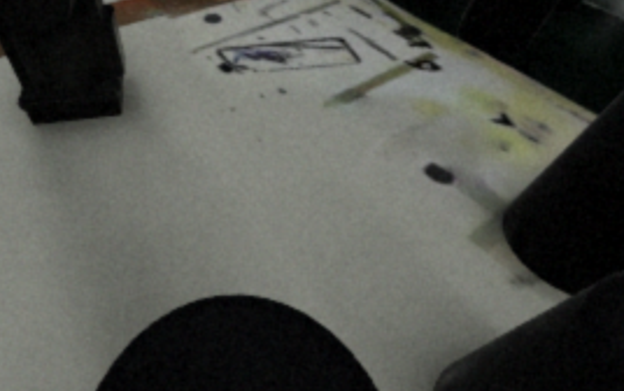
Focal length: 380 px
Q1. In the actual world, point x=147, y=175 is how far from point x=471, y=17? Measure in centimeters.
A1. 30.7

Q2. For this image, determine the depth of point x=522, y=347. Measure in centimeters.
A2. 13.0

Q3. Could you estimate how far point x=410, y=292 is from the camera? Measure in centimeters.
A3. 20.5

Q4. Tell me whether point x=147, y=175 is closer to the camera than point x=471, y=17.
A4. Yes

Q5. Of point x=378, y=164 and point x=38, y=359, which has the smaller depth?
A5. point x=38, y=359

Q6. Camera distance of point x=143, y=278? Measure in centimeters.
A6. 17.8

Q7. how far apart point x=38, y=359 and point x=410, y=292
Measure in centimeters.
A7. 17.3

